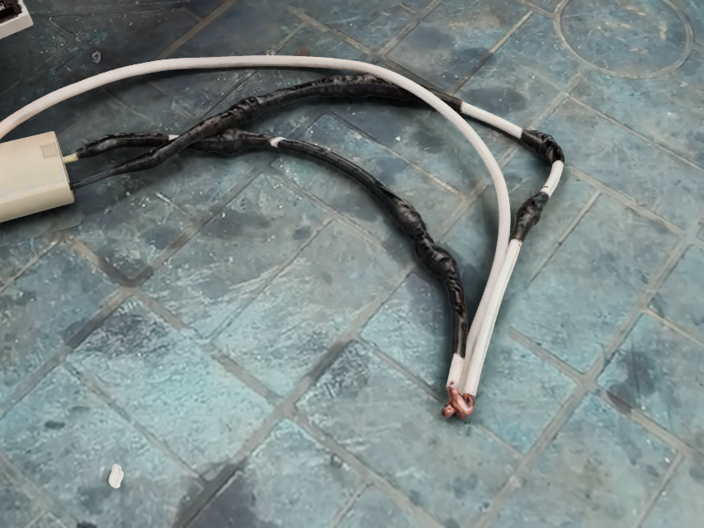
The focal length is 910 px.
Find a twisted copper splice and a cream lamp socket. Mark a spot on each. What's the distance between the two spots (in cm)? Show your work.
Twisted copper splice: pixel (453, 401), depth: about 36.7 cm
Cream lamp socket: pixel (21, 181), depth: about 40.3 cm
Offset across the image: about 20.7 cm
Depth offset = 40.3 - 36.7 = 3.6 cm
Total distance = sqrt(offset across the image^2 + depth offset^2) = sqrt(20.7^2 + 3.6^2) = 21.0 cm
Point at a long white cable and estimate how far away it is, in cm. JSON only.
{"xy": [503, 234], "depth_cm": 40.4}
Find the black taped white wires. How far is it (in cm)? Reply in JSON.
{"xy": [224, 140], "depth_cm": 43.7}
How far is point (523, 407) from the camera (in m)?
0.375
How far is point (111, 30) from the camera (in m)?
0.494
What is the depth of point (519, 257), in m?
0.414
